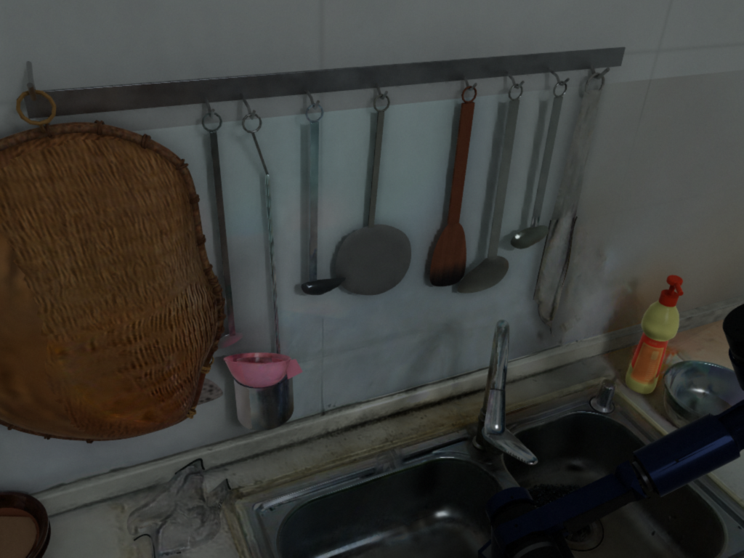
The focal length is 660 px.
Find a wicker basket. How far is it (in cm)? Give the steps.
Pixel: (144, 289)
Edges: (112, 125), (112, 440)
Size in the image = 440 - 125 = 315 px
True size ≈ 41.8 cm
Distance from the camera = focal length × true size / size in the image = 660 × 41.8 / 315 = 87.6 cm
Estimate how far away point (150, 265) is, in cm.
79.7
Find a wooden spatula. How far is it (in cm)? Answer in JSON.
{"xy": [450, 257], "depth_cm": 110.5}
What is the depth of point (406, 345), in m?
1.204
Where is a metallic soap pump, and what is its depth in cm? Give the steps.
Pixel: (606, 387)
Edges: (601, 414), (604, 379)
Size in the image = √((604 - 601)² + (414 - 379)²) = 35 px
True size ≈ 6.9 cm
Distance from the camera = focal length × true size / size in the image = 660 × 6.9 / 35 = 130.1 cm
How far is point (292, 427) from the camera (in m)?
1.165
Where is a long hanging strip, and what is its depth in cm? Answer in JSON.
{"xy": [550, 286], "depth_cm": 126.0}
